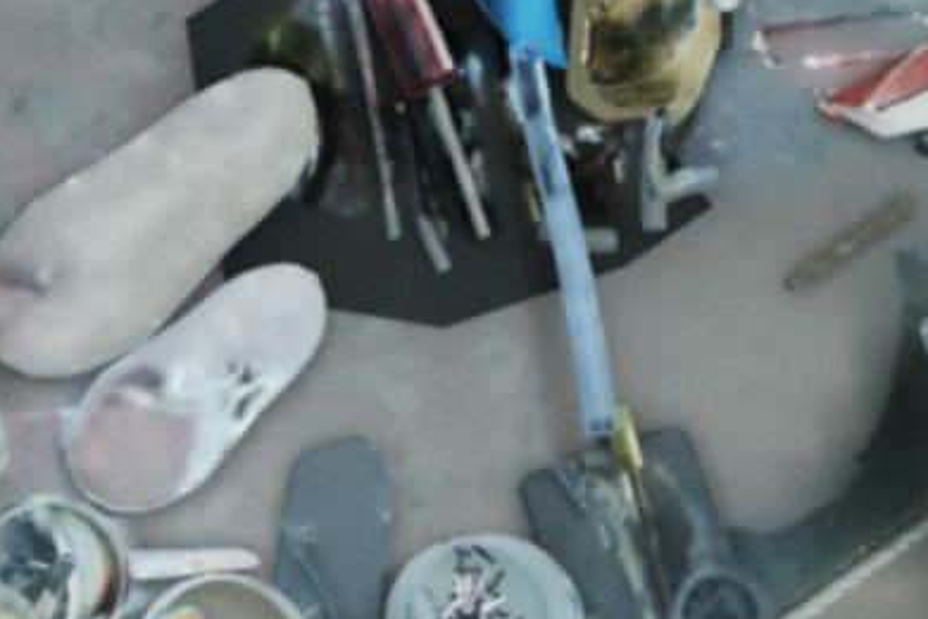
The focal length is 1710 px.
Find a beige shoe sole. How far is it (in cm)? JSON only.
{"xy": [174, 182], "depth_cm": 82.6}
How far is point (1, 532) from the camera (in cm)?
78.0
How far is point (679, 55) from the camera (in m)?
0.870
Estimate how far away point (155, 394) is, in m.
0.826
